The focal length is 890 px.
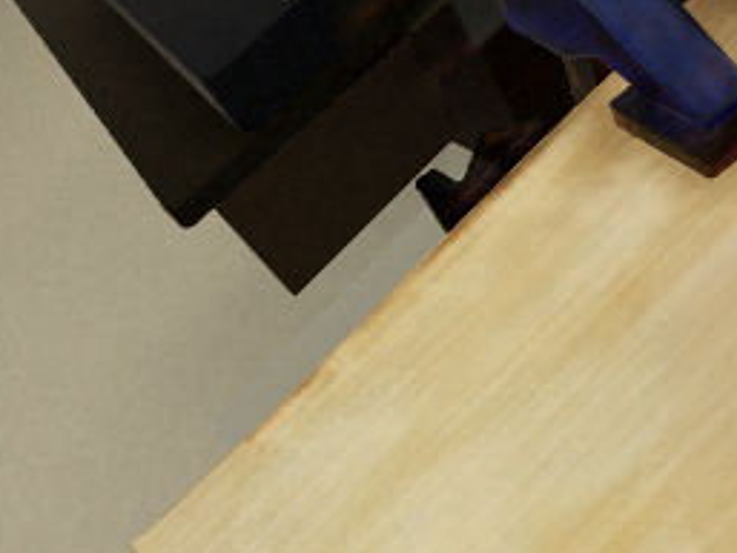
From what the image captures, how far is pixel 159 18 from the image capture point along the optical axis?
1.721 ft

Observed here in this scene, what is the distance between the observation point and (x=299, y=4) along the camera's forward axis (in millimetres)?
459

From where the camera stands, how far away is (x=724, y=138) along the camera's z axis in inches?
8.23

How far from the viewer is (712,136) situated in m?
0.211

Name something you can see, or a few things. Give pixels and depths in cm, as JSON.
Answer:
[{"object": "blue clamp", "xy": [620, 18], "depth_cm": 21.0}]

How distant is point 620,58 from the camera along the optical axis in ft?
0.725

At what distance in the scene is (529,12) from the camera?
246 millimetres

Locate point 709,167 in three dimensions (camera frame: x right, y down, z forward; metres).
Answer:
(0.074, -0.024, 0.211)

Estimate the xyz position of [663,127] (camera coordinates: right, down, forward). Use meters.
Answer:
(0.066, -0.034, 0.218)

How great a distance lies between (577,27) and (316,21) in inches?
10.35

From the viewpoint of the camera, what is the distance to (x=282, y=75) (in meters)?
0.474

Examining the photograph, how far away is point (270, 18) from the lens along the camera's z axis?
46.0 centimetres
